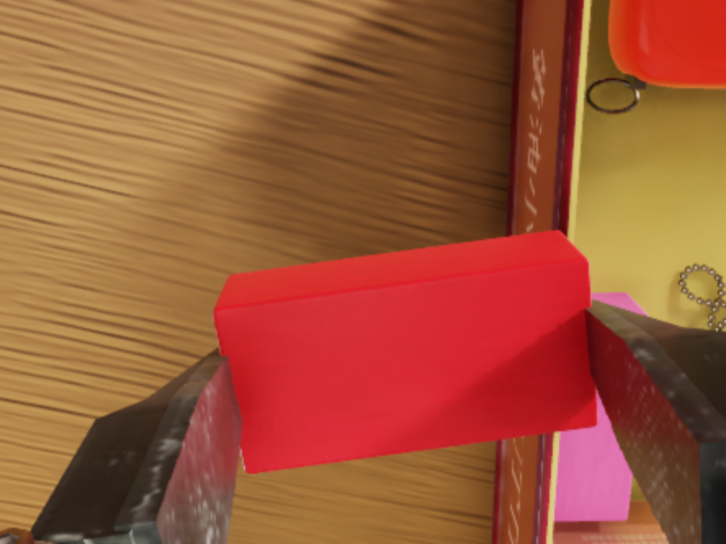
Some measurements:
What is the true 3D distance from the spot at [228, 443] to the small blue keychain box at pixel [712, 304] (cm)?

15

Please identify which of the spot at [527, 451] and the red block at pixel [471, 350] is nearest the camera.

red block at pixel [471, 350]

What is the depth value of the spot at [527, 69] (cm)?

19

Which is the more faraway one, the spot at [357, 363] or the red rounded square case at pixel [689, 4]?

red rounded square case at pixel [689, 4]

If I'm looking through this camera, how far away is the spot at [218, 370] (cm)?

12

